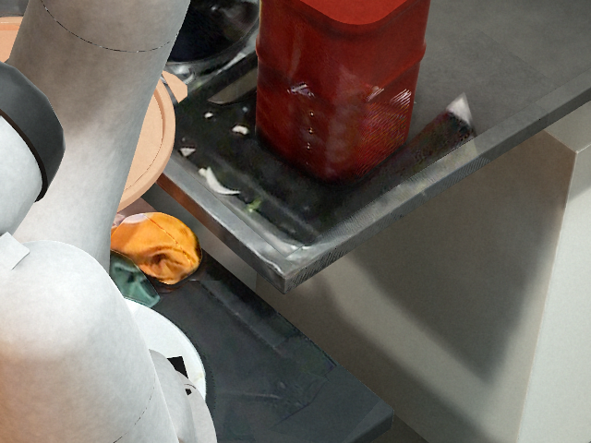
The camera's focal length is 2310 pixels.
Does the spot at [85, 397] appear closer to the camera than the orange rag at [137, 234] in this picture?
Yep.

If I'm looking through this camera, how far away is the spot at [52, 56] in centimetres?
166

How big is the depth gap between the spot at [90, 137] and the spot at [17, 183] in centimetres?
35

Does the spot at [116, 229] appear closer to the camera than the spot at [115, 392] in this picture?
Nope.

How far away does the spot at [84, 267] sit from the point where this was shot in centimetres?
134

